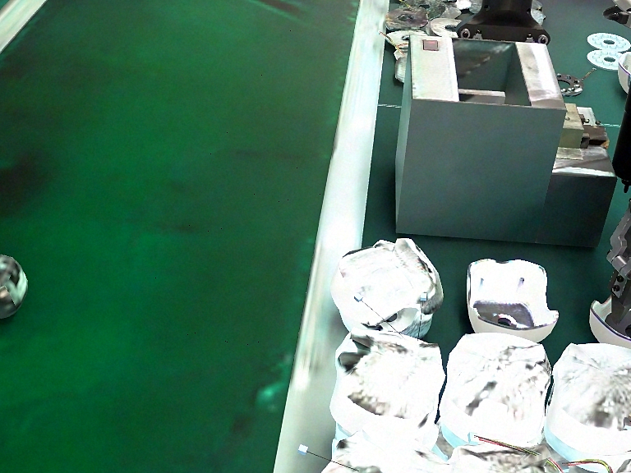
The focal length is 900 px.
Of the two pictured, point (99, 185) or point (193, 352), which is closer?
point (193, 352)

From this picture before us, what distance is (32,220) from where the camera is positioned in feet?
2.804

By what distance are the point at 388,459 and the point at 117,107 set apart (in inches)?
25.55

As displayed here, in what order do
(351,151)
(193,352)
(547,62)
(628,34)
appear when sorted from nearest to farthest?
(193,352) < (547,62) < (351,151) < (628,34)

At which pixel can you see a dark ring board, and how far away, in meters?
(573, 80), 1.121 meters

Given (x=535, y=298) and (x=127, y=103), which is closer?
(x=535, y=298)

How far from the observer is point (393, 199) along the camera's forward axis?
0.905m

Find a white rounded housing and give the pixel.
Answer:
[508, 409]

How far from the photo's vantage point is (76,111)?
1.022 metres

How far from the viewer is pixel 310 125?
3.340ft

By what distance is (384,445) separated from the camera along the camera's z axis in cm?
51.3

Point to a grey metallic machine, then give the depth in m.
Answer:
[502, 117], 0.771 m

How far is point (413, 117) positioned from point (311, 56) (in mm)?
412

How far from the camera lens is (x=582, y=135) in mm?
826

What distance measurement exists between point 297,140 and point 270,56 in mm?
209

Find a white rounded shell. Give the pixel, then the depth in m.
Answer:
(601, 389), 0.564 m

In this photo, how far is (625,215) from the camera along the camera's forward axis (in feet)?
2.167

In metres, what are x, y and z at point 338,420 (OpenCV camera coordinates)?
(0.014, 0.113, 0.557)

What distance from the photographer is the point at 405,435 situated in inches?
21.82

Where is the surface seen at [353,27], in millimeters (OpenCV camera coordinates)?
(52, -286, 1233)

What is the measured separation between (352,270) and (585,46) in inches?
26.17
